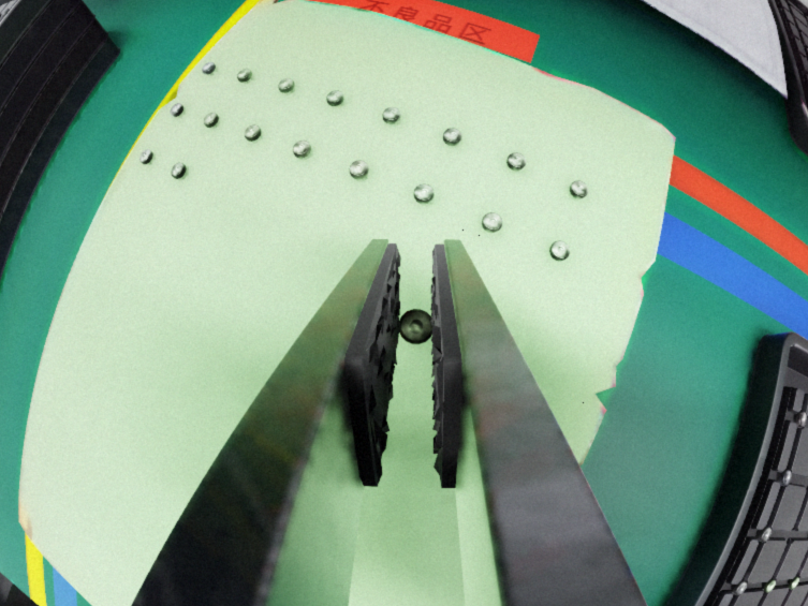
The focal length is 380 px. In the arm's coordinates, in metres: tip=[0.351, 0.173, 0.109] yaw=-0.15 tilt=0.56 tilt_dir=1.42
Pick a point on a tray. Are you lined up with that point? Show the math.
Tray: at (70, 75)
Where the gripper would land: (420, 317)
Error right in the image ~ -0.249 m
Error up in the image ~ 0.155 m
Image right, in the arm's axes = (cos(yaw), sin(yaw)) = (cos(-0.15), sin(-0.15)) = (0.989, -0.149)
Image up, in the arm's axes = (-sin(yaw), cos(yaw)) = (0.149, 0.989)
Move = error right * image right + error up * image up = -0.249 * (0.989, -0.149) + 0.155 * (0.149, 0.989) = (-0.223, 0.190) m
Goal = tip + move = (0.351, 0.173) + (-0.223, 0.190) = (0.128, 0.363) m
Distance to move = sqrt((-0.223)**2 + 0.190**2) = 0.293 m
Lined up (within 0.02 m)? 0.293 >= 0.02, so no
